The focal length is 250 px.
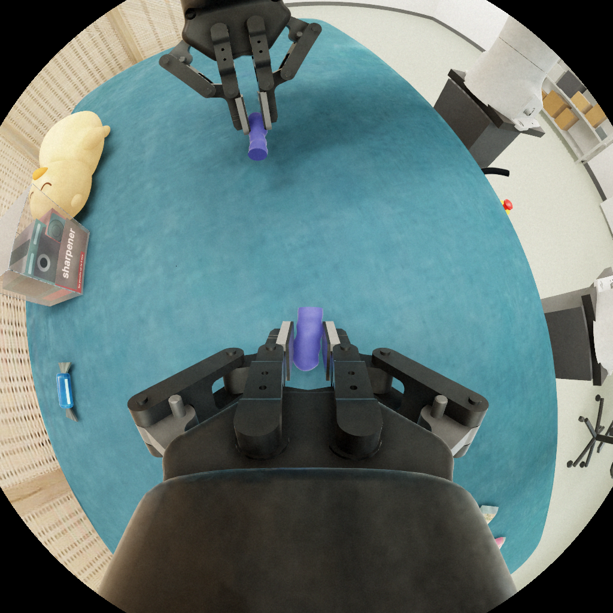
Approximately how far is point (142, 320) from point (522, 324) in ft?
1.36

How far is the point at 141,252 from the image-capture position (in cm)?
21.2

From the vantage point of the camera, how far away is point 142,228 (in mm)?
216

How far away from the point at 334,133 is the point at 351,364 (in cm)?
27.1

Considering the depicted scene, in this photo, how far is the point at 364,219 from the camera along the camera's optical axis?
221 mm

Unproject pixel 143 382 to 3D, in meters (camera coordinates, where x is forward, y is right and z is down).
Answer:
(0.194, -0.158, 0.073)

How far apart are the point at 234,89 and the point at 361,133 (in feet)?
0.54

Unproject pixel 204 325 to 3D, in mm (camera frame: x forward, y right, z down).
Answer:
(203, -90, 17)

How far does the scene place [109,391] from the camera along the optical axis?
0.623ft

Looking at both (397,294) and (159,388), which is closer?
(159,388)

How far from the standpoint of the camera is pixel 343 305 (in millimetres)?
208

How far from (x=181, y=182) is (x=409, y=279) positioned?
26.2 centimetres

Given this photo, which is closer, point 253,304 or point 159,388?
point 159,388

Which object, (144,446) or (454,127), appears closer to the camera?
(144,446)

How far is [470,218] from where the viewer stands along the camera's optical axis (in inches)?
8.90

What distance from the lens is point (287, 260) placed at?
0.699 feet

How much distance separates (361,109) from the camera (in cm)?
24.7
